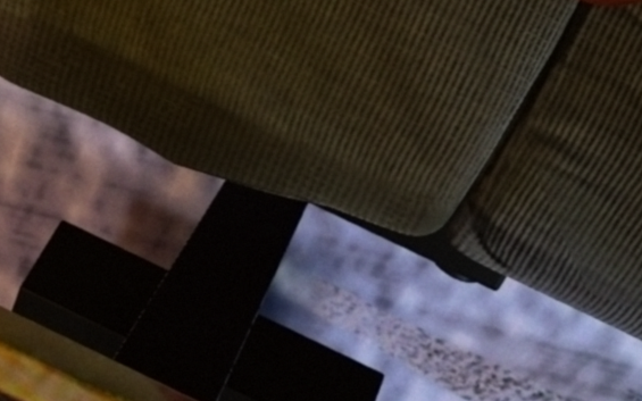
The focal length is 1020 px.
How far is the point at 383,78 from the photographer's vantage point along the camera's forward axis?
705 mm

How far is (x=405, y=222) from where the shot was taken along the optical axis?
2.459ft

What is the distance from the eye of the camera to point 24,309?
121.1 cm

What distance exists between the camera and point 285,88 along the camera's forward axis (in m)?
0.720

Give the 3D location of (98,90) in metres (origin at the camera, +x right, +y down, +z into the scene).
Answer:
(-0.165, -0.082, 0.750)

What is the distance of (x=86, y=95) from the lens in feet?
2.475

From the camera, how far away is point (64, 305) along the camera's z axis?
120.2cm

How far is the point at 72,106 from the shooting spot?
76.6 centimetres

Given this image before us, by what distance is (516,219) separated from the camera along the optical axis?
75.1 cm

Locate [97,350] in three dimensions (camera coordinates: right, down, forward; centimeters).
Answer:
(-26.5, 17.6, 121.6)

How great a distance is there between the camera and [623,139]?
719 millimetres
